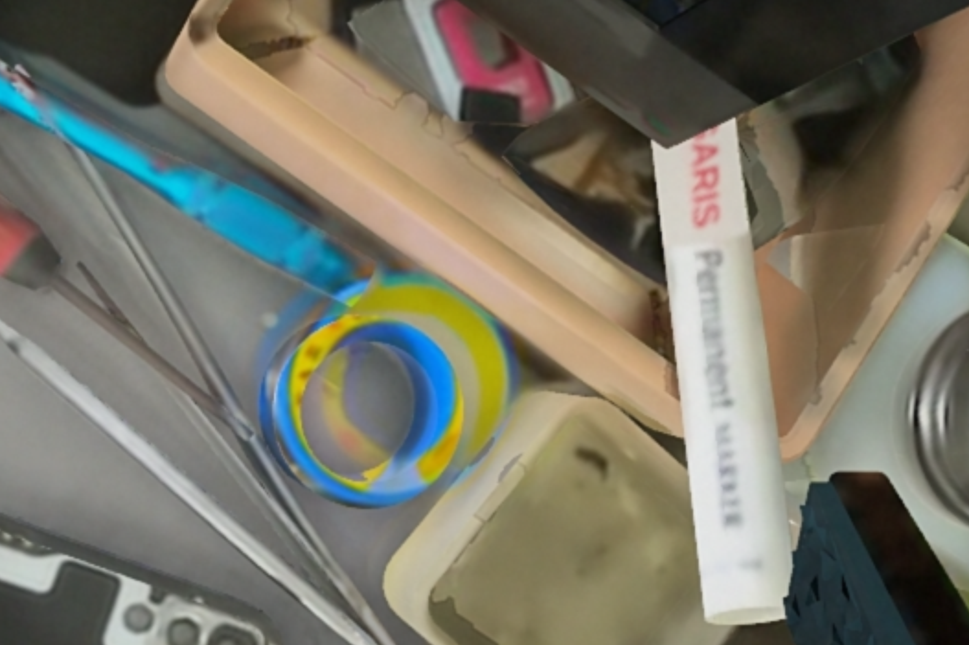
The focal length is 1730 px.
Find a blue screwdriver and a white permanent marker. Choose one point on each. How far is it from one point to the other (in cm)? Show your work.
Blue screwdriver: at (186, 190), depth: about 31.8 cm
White permanent marker: at (729, 280), depth: about 28.3 cm
Gap across the image: about 9.2 cm
Depth gap = 31.8 - 28.3 = 3.5 cm
Total distance = sqrt(gap across the image^2 + depth gap^2) = sqrt(9.2^2 + 3.5^2) = 9.8 cm
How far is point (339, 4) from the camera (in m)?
0.329
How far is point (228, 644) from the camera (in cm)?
32.7
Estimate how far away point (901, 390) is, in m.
0.297
